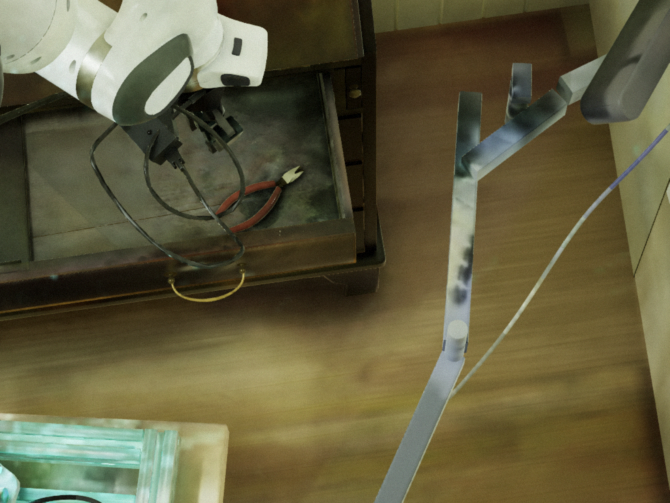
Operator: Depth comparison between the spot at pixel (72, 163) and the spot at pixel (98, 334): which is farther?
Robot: the spot at pixel (98, 334)
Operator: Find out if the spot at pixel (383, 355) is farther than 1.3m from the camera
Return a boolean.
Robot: true
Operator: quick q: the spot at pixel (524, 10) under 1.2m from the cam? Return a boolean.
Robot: false
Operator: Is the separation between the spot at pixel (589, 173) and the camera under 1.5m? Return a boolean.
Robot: false
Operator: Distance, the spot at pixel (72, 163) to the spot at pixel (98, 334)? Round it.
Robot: roughly 0.7m
